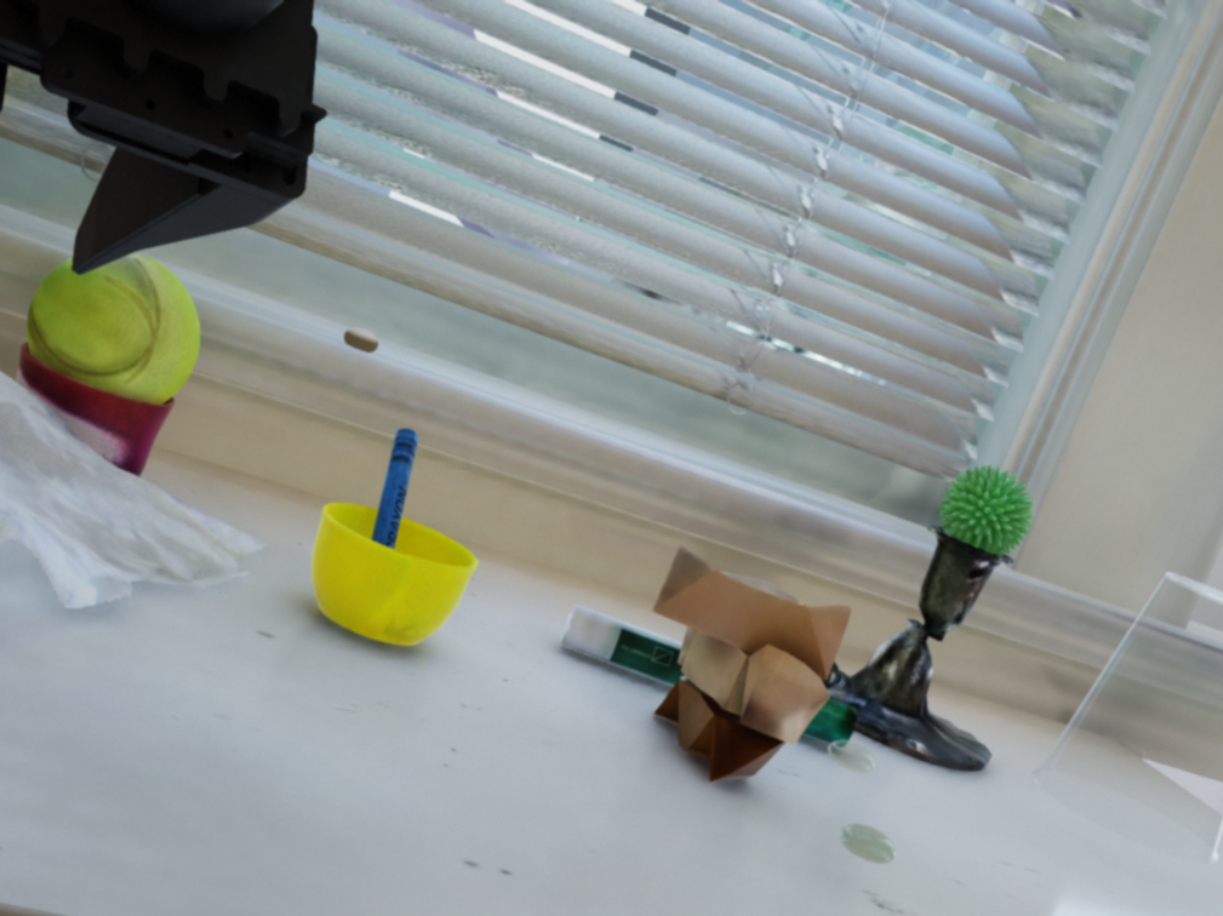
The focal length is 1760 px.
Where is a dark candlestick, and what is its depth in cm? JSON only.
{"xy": [906, 665], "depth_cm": 76.5}
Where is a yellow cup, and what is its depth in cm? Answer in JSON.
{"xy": [369, 590], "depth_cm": 58.7}
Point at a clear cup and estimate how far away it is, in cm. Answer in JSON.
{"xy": [1206, 648], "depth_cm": 74.4}
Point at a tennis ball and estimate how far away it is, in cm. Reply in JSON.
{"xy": [109, 325], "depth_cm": 62.3}
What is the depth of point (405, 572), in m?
0.59
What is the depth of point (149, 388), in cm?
64.0
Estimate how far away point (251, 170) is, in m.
0.44
